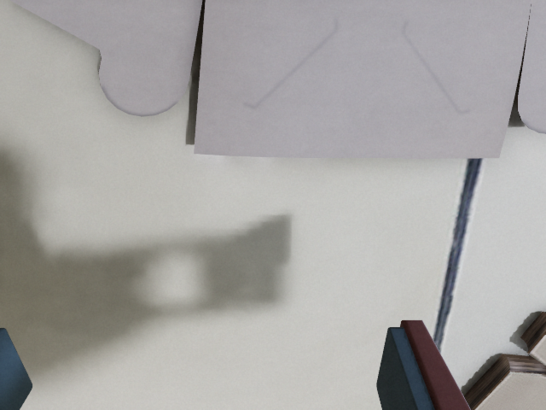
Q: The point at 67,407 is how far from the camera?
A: 0.187 metres
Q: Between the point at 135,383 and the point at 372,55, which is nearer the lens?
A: the point at 372,55
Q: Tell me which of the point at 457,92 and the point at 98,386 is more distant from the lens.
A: the point at 98,386
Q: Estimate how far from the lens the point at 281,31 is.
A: 0.100 metres
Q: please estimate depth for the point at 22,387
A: 0.085 metres
